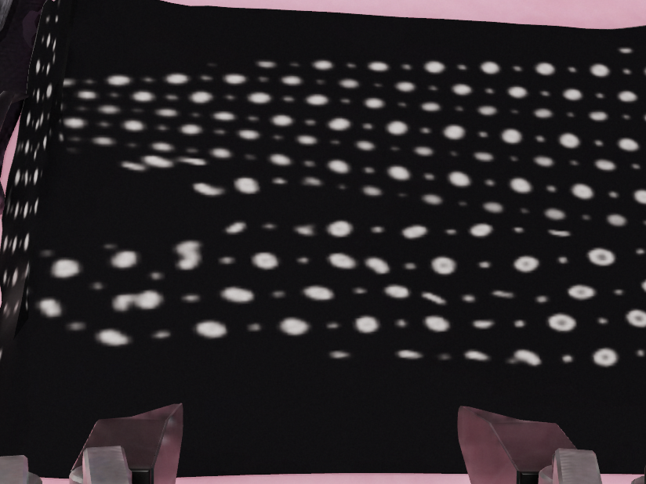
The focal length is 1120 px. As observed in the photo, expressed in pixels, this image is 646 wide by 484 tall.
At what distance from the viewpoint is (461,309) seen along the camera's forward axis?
41.6 centimetres

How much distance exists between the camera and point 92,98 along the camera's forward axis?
0.464 metres

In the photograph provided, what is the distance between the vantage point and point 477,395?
0.397 m

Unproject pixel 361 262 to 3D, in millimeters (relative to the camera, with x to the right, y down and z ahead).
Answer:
(14, 8, 426)

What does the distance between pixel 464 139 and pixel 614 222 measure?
0.069 metres

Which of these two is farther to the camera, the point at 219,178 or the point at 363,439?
the point at 219,178

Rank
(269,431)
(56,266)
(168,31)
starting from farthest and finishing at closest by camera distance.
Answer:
(168,31) → (56,266) → (269,431)

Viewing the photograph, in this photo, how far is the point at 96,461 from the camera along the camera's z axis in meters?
0.149

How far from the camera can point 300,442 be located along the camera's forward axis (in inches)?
15.18

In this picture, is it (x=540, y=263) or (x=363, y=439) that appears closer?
(x=363, y=439)

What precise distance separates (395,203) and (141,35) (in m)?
0.137

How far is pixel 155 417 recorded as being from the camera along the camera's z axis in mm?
200

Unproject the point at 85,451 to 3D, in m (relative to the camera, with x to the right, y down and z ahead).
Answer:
(-0.033, 0.029, 0.154)

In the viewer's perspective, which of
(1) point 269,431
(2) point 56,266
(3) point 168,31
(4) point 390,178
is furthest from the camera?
(3) point 168,31

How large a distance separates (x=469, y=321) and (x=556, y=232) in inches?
2.14

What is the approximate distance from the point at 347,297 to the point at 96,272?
9.5cm

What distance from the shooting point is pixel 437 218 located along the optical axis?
438 mm

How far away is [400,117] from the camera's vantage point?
1.525ft

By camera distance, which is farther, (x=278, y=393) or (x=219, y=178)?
(x=219, y=178)

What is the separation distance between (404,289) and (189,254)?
0.083 metres

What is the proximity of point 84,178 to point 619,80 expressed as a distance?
0.752ft

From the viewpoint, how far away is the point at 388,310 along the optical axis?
415mm

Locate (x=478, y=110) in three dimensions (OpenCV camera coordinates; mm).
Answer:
(65, -55, 468)
